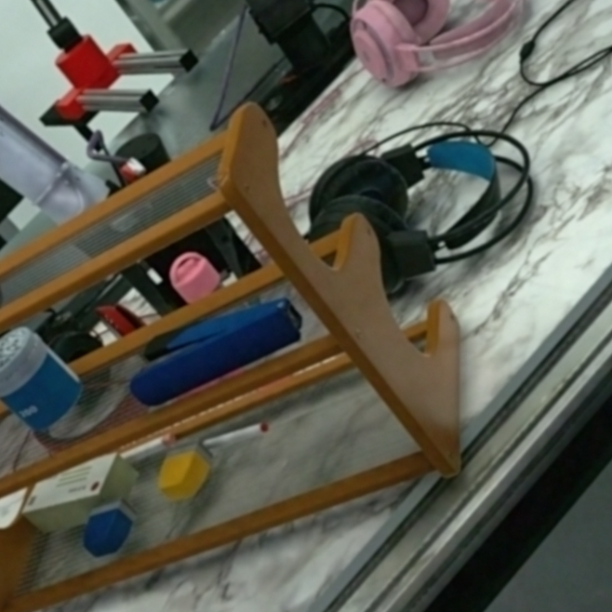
Question: How far off is the wooden rack at (313, 431) from whoever took this picture? Measure in millimeters. Leave out the unit.
Answer: 966

Question: Tell me the distance between the camera and the black headphone cable at (531, 43). Measure in millimeters. Leave out the unit.
Answer: 1293

Question: Need depth of the pink headphones at (400, 20) from the camera. Measure in millimeters. Leave out the unit.
Answer: 1367

Question: What's the length of the vector from the black headphones at (355, 188) to the pink headphones at (400, 20)? Measure in millimeters. Leave out the unit.
Answer: 348

Question: Depth to the jar at (34, 395), please. Measure in millimeters. Leave out the unit.
Answer: 933

